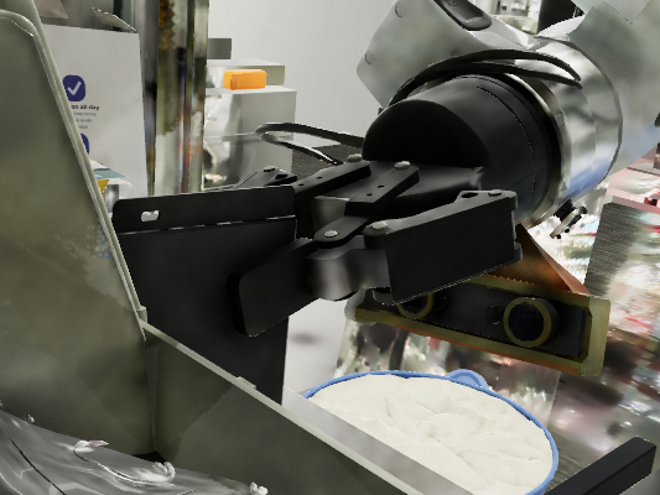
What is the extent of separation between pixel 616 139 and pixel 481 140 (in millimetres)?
99

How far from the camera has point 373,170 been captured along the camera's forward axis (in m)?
0.376

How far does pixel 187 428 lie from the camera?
22.5 cm

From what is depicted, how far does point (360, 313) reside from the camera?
0.477 meters

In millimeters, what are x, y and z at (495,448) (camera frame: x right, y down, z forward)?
(386, 468, 2057)

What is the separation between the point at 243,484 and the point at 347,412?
197.1 centimetres

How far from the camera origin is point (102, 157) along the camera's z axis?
43.4cm

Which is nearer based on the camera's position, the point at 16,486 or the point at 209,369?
the point at 16,486

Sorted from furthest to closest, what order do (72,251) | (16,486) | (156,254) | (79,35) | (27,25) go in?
(79,35) > (156,254) > (72,251) > (27,25) > (16,486)

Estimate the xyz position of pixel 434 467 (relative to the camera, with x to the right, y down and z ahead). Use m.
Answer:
(0.232, 0.491, 1.972)

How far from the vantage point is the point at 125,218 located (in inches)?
10.16

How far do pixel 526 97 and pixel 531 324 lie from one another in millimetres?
101

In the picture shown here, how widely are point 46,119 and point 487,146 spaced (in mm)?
210

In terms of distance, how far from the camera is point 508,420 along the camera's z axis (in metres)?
2.181

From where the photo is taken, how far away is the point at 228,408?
210 millimetres

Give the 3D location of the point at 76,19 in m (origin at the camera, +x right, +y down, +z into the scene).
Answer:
(-0.129, -0.116, 0.448)

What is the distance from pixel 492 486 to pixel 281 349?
5.590 feet

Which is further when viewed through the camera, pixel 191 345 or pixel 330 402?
pixel 330 402

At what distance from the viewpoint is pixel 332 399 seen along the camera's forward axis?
2212mm

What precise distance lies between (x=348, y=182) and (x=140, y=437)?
159 mm

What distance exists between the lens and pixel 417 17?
16.54 inches

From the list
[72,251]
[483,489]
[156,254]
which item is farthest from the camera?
[483,489]

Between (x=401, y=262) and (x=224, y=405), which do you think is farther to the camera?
(x=401, y=262)
